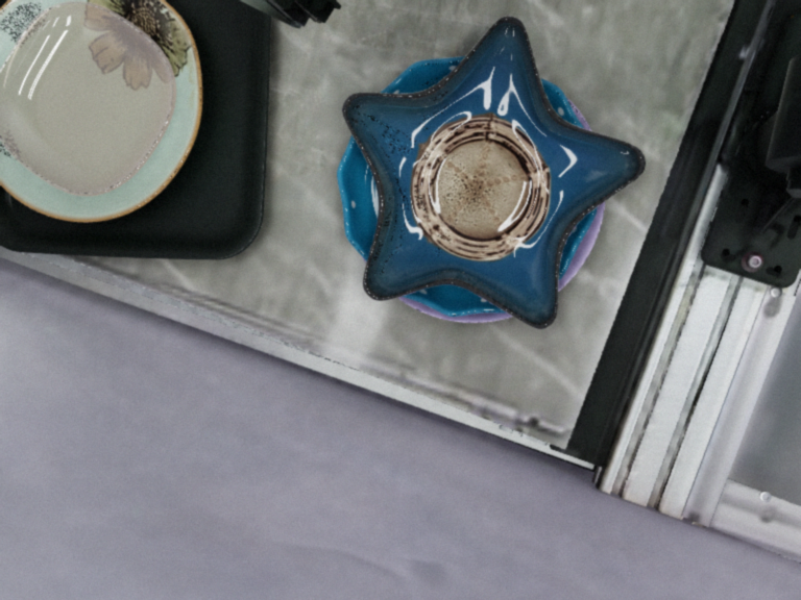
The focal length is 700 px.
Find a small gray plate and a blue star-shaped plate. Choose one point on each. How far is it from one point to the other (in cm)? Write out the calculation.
Small gray plate: pixel (79, 88), depth ≈ 59.1 cm
Blue star-shaped plate: pixel (492, 208), depth ≈ 54.5 cm
Difference across the image ≈ 35.7 cm
Depth difference = 59.1 - 54.5 = 4.6 cm
Total distance = √(difference across the image² + depth difference²) = √(35.7² + 4.6²) = 36.0 cm
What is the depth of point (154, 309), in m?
0.65
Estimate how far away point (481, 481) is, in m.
0.47
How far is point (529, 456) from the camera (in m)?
0.61
